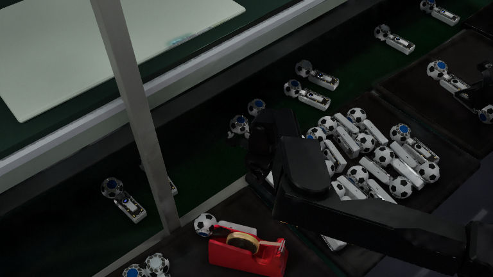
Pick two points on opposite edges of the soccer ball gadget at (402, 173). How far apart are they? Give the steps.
Actual size ~ 17.2 cm
Edge pixels: (375, 149), (419, 189)
Apparent size = sqrt((419 - 375)**2 + (189 - 149)**2) = 59 px
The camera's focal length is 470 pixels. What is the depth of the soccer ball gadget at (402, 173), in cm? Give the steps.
Distance = focal length * actual size / apparent size = 470 * 17.2 / 59 = 137.0 cm
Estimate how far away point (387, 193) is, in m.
1.327
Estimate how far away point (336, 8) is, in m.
2.074
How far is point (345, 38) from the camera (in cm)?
192.2
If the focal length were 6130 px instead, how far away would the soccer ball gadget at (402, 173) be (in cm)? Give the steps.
Distance = focal length * actual size / apparent size = 6130 * 17.2 / 59 = 1787.1 cm
